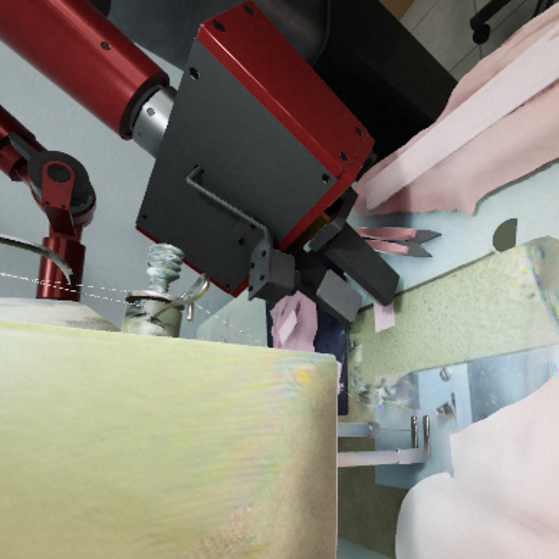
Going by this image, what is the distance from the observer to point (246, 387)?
0.341ft

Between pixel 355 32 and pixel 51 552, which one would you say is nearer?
pixel 51 552

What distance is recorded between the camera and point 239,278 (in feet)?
0.872

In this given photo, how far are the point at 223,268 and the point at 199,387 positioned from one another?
6.75 inches

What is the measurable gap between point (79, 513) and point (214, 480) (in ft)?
0.093

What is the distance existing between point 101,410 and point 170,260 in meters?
0.089

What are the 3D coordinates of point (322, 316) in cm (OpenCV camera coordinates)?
(4.9, 4.3, 33.0)

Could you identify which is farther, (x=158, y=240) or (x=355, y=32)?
(x=355, y=32)

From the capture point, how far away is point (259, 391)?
105 mm

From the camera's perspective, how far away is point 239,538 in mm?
85

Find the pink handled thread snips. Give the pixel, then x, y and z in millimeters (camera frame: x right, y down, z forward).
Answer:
[401, 234], at (96, -28, 251)

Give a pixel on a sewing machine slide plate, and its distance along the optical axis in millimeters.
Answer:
(495,393), 156 millimeters

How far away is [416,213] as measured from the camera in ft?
0.845

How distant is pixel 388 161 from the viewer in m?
0.300

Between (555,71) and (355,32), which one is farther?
(355,32)

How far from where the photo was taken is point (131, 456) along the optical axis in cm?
8.4

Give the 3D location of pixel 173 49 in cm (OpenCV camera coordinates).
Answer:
(-10.5, -25.3, 49.9)

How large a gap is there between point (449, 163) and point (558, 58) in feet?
0.223

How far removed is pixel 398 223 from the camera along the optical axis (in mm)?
272
